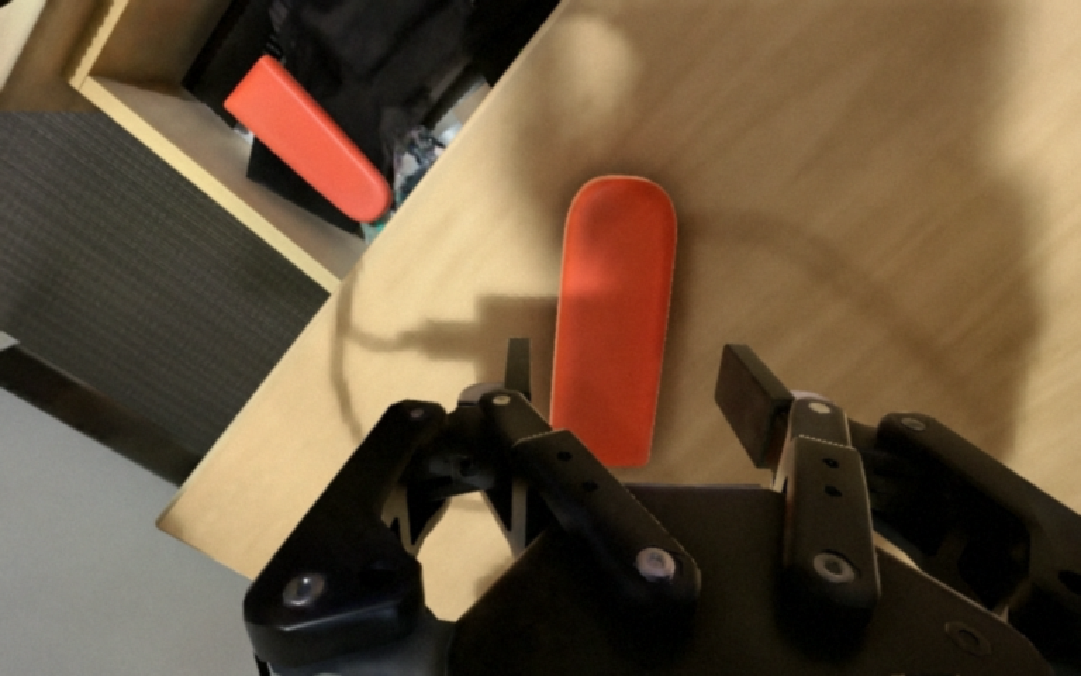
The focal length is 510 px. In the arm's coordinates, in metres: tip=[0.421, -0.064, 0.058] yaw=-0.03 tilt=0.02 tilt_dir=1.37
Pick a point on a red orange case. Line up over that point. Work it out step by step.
Red orange case: pixel (601, 349)
Spot straight below the gripper: (614, 337)
Offset right in the picture: about -0.004 m
Offset up in the picture: about -0.006 m
Picture right, in the arm's axes = (cos(yaw), sin(yaw)) = (cos(-0.03), sin(-0.03)) = (1.000, -0.030)
Picture up, in the arm's axes = (-sin(yaw), cos(yaw)) = (0.030, 1.000)
Move = offset right * picture right + offset up * picture up = -0.004 * (1.000, -0.030) + (-0.006) * (0.030, 1.000) = (-0.004, -0.006) m
Goal = tip + move = (0.421, -0.064) + (-0.004, -0.006) = (0.417, -0.070) m
Length of the move = sqrt((-0.004)^2 + (-0.006)^2) = 0.007 m
Lined up before moving (within 0.02 m)? 0.007 < 0.02, so yes
